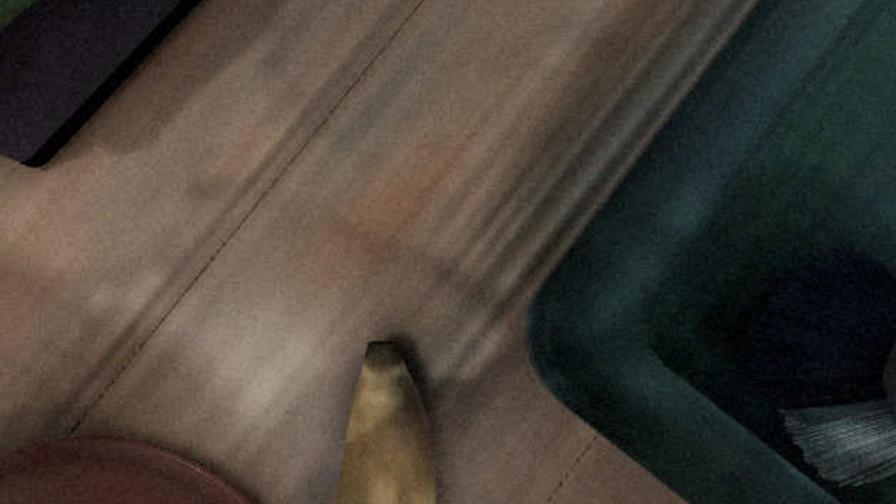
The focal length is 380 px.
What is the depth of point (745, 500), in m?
0.066
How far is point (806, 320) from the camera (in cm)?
11.9
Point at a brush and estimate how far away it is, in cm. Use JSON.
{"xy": [866, 361], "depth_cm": 10.6}
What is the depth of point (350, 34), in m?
0.143
